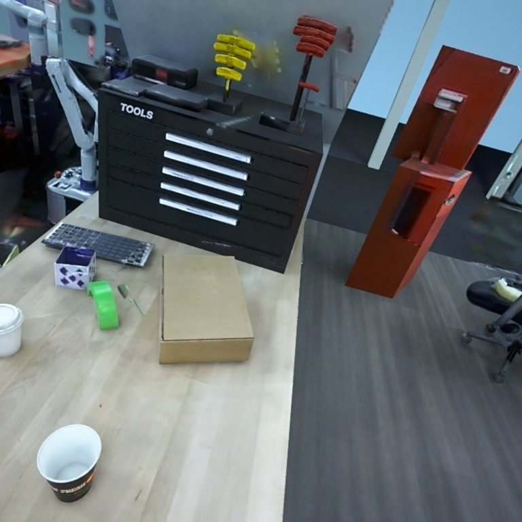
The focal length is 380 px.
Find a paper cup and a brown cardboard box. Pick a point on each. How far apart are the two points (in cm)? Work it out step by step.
Paper cup: at (62, 468), depth ≈ 65.2 cm
Brown cardboard box: at (213, 319), depth ≈ 90.8 cm
Offset across the image ≈ 31.4 cm
Depth offset = 90.8 - 65.2 = 25.6 cm
Distance = sqrt(offset across the image^2 + depth offset^2) = sqrt(31.4^2 + 25.6^2) = 40.5 cm
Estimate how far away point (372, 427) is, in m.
1.895
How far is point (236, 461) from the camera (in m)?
0.738
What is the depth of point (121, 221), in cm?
128.8
